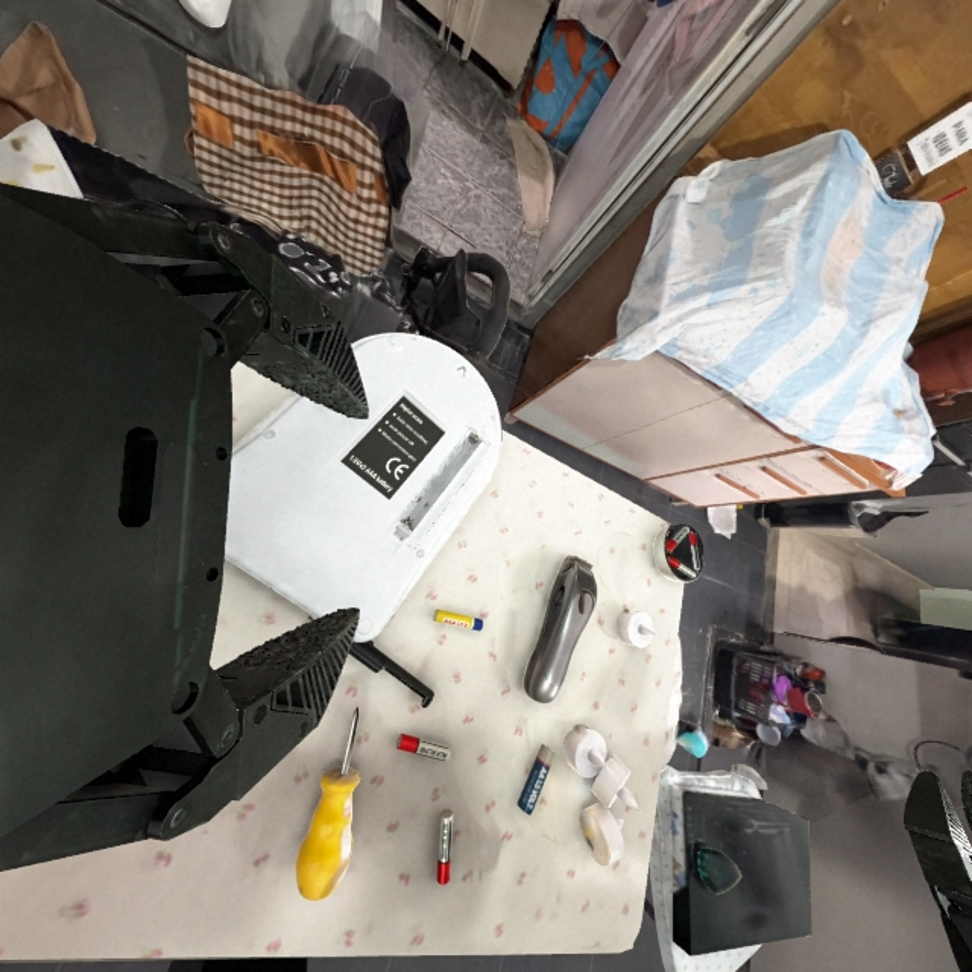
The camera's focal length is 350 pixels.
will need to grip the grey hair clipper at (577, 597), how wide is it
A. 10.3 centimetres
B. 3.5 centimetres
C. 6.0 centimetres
B
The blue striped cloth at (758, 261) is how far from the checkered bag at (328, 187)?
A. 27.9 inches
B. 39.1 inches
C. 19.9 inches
B
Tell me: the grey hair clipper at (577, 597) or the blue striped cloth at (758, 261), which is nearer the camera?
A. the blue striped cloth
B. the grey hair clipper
B
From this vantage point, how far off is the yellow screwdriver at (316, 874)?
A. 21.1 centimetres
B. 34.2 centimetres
A
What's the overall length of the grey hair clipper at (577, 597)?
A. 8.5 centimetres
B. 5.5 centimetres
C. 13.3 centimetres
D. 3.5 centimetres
C
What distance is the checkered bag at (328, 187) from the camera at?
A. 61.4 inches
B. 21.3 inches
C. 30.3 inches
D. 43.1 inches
C
